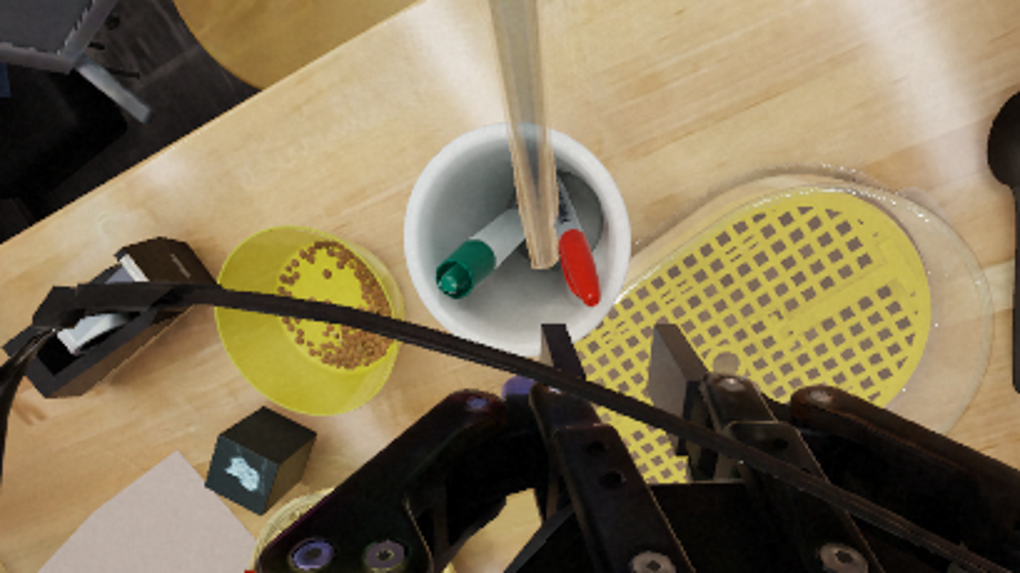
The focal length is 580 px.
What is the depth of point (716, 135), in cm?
32.4
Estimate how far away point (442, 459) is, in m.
0.103
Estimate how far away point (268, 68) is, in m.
0.666
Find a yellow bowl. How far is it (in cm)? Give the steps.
Position in the image: (250, 332)
Endpoints: (224, 350), (386, 382)
Size in the image = sqrt((386 - 224)^2 + (382 - 350)^2) = 165 px
Real size ≈ 10.6 cm
Distance from the camera = focal length * real size / size in the image = 580 * 10.6 / 165 = 37.3 cm
